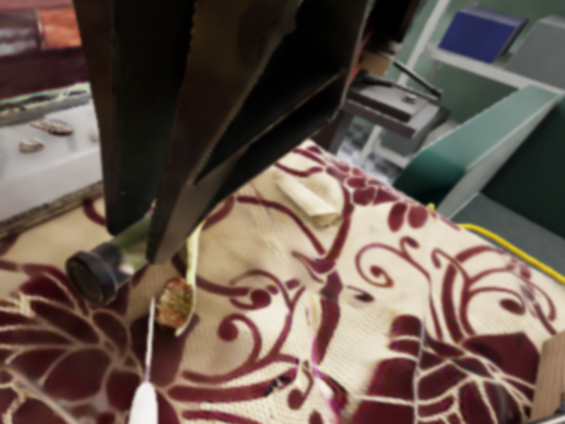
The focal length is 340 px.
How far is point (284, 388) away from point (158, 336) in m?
0.07

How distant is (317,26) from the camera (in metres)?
0.09

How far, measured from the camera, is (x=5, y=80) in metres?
0.24

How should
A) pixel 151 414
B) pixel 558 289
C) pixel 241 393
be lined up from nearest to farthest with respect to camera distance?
1. pixel 151 414
2. pixel 241 393
3. pixel 558 289

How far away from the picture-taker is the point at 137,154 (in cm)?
9.3

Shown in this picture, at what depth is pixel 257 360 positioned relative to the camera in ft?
0.58

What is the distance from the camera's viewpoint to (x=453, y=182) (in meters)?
0.48

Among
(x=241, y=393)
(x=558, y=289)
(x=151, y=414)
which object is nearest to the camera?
(x=151, y=414)

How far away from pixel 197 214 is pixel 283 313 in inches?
4.62

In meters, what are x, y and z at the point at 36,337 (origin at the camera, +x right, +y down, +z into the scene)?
(-0.126, 0.064, 0.144)

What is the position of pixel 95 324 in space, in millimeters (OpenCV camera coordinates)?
(-104, 61, 162)

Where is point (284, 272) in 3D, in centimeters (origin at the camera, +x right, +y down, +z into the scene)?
(-0.5, 4.2, 23.1)

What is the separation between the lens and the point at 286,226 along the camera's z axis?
269mm

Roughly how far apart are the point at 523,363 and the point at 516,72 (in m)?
1.43

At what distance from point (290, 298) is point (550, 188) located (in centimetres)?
76.6

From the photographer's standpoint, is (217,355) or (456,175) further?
(456,175)

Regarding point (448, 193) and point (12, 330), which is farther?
point (448, 193)

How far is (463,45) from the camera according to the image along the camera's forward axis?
1456 millimetres

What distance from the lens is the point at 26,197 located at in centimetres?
19.8

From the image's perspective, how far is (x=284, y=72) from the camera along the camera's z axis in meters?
0.10

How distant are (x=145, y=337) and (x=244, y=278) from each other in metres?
0.07

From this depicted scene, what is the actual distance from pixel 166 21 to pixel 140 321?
15.1 centimetres
